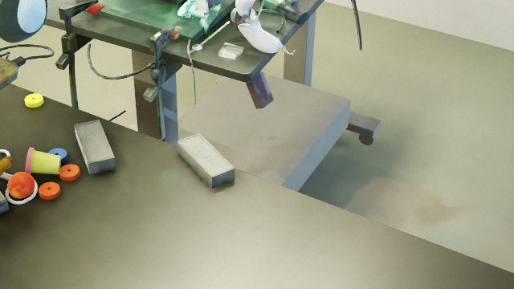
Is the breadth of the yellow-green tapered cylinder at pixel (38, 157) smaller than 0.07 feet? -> Nope.
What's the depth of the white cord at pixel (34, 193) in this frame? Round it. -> 5 feet.
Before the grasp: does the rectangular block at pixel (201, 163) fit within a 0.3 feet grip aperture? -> Yep.
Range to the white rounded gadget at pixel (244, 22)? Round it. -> 5 feet.
